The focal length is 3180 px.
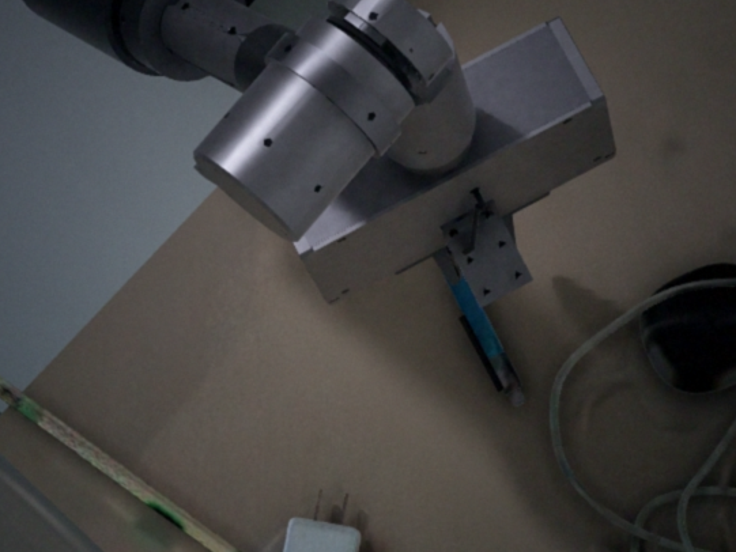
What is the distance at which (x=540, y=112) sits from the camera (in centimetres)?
136.7

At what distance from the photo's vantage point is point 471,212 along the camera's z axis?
4.639 feet

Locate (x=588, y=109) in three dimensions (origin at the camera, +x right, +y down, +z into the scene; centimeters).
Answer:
(9.5, -7.2, 136.8)

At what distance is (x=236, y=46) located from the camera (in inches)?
50.10

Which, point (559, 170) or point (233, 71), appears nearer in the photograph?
point (233, 71)

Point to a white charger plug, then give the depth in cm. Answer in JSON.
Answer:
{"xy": [317, 545], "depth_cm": 155.4}

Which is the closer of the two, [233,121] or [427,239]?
[233,121]

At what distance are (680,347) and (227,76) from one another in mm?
362

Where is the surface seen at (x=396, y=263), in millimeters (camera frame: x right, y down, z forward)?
(13, -6, 1432)

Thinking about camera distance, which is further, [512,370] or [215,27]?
[512,370]

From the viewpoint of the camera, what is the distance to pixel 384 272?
143.6 centimetres

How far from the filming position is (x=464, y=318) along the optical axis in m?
1.576

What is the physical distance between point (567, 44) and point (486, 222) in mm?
100

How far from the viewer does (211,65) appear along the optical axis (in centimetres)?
129.1

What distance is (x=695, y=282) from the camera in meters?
1.539

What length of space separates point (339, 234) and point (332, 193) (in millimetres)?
140

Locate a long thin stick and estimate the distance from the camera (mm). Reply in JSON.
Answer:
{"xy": [114, 473], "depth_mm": 1582}

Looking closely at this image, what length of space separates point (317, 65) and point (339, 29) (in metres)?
0.035

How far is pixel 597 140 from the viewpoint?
141.1 centimetres
